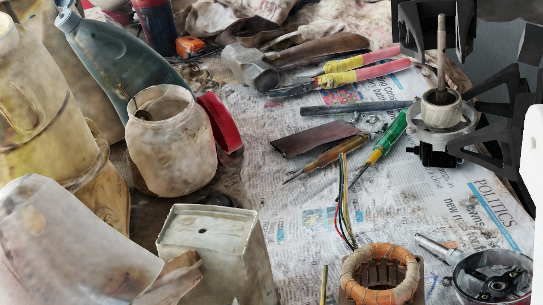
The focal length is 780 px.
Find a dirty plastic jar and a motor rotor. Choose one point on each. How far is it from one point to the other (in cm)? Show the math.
Dirty plastic jar: pixel (187, 162), depth ≈ 84.9 cm
Motor rotor: pixel (447, 110), depth ≈ 84.1 cm
Offset across the image ≈ 28.9 cm
Depth offset = 84.9 - 84.1 = 0.8 cm
Total distance = sqrt(offset across the image^2 + depth offset^2) = sqrt(28.9^2 + 0.8^2) = 28.9 cm
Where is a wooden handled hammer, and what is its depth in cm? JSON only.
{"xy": [256, 67], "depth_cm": 104.1}
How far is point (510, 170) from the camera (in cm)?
80.3
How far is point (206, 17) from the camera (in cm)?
116.9
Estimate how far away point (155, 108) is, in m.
0.904
